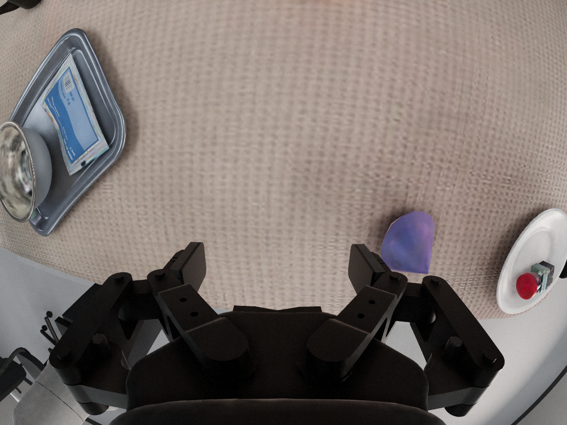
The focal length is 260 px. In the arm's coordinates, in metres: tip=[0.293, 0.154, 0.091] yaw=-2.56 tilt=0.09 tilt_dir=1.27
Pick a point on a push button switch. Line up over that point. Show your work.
Push button switch: pixel (533, 281)
Going straight down, the gripper lands at: (285, 203)
Error right in the picture ≈ 0.349 m
Error up in the picture ≈ -0.087 m
Picture right, in the arm's axes = (cos(yaw), sin(yaw)) = (cos(-2.56), sin(-2.56)) = (-0.836, -0.549)
Picture up, in the arm's axes = (-sin(yaw), cos(yaw)) = (0.549, -0.836)
Move = error right * picture right + error up * picture up = 0.349 * (-0.836, -0.549) + (-0.087) * (0.549, -0.836) = (-0.340, -0.119) m
New position = tip + move = (0.293, 0.154) + (-0.340, -0.119) = (-0.047, 0.035) m
Distance to move = sqrt((-0.340)^2 + (-0.119)^2) = 0.360 m
Lined up already (within 0.02 m)? 0.360 >= 0.02, so no
